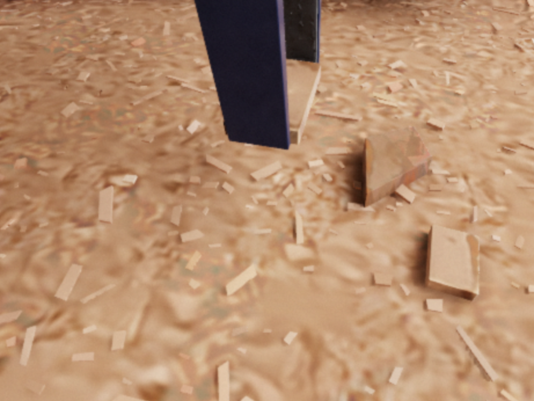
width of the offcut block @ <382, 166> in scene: 1.7 inches
